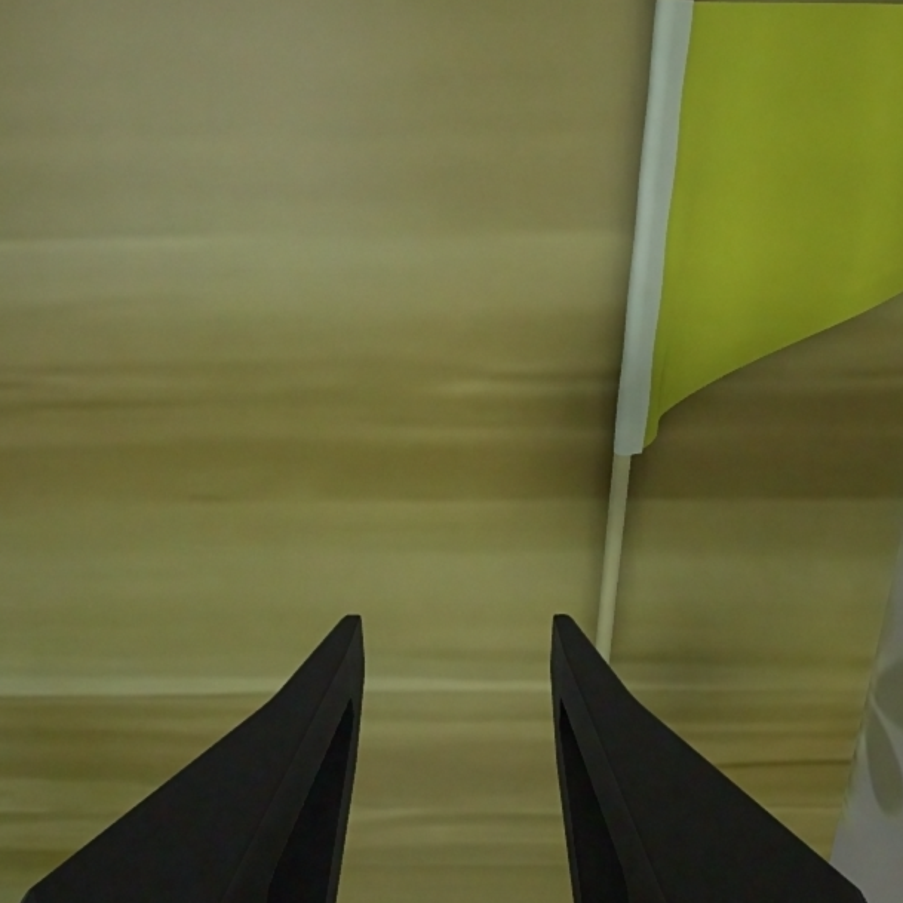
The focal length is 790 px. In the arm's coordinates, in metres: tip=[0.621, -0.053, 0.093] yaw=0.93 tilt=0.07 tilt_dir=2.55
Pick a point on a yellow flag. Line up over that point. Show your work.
Yellow flag: pixel (866, 120)
Going straight down, the gripper lands at: (464, 403)
Offset right in the image ≈ 0.112 m
Offset up in the image ≈ 0.086 m
Image right, in the arm's axes = (cos(yaw), sin(yaw)) = (cos(0.93), sin(0.93)) = (0.598, 0.802)
Image up, in the arm's axes = (-sin(yaw), cos(yaw)) = (-0.802, 0.598)
Move = offset right × image right + offset up × image up = 0.112 × (0.598, 0.802) + 0.086 × (-0.802, 0.598) = (-0.002, 0.141) m
Target = tip + move = (0.621, -0.053) + (-0.002, 0.141) = (0.619, 0.088) m
Length of the move = √((-0.002)² + 0.141²) = 0.141 m
Lined up to begin with (within 0.02 m)? 0.141 ≥ 0.02, so no
